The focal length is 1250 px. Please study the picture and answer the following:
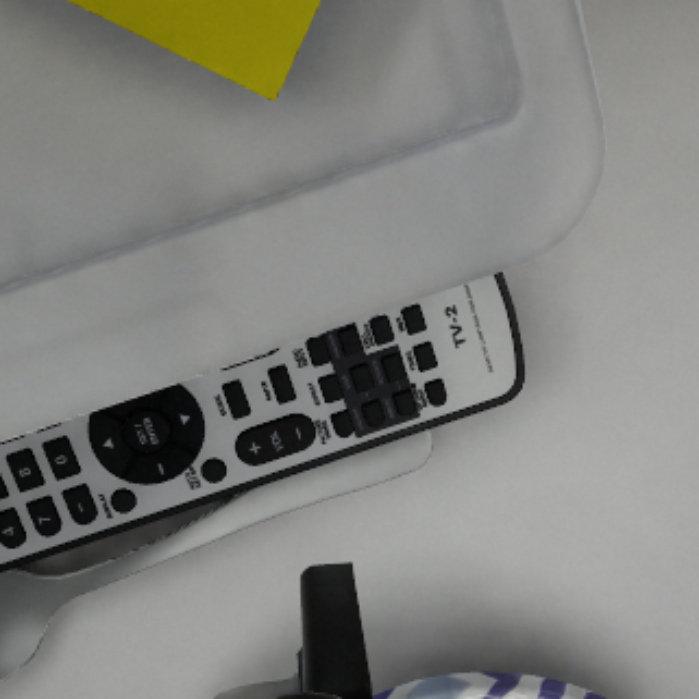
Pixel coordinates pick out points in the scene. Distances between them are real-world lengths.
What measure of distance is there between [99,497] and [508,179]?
161mm

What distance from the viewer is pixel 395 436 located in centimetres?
33.3

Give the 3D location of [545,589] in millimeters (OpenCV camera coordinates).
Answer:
(59, 72, 373)

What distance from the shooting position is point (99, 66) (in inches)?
8.21

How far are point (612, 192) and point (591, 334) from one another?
0.040m

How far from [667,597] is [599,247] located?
0.366ft

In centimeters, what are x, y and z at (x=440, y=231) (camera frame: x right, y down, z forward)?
(1.6, -2.0, 21.7)

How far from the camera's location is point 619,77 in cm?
33.9

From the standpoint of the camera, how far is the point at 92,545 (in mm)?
354

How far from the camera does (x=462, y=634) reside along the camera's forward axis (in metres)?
0.374

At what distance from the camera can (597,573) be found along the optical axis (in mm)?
374

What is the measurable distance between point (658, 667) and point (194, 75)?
0.257 m

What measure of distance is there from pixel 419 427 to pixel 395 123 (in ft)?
0.433

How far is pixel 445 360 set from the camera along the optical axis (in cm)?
33.0

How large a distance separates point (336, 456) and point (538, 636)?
3.77 inches

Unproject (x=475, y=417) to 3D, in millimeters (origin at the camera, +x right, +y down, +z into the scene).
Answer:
(36, 19, 358)

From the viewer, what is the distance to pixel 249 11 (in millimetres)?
190

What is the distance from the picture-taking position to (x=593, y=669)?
382mm
